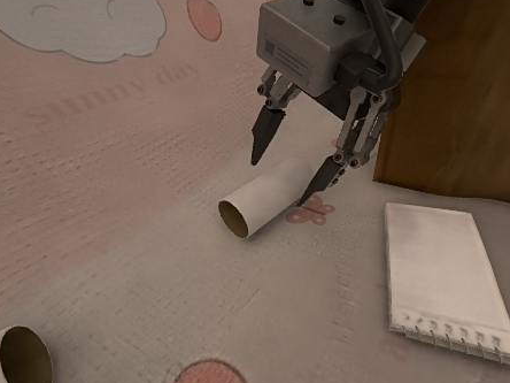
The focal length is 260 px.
<question>Pick the nearer of the white paper tube located at 240,207 and the white spiral notepad.</question>
<answer>the white spiral notepad</answer>
<question>Could you tell me the width of the white spiral notepad?</question>
<answer>3.0 inches</answer>
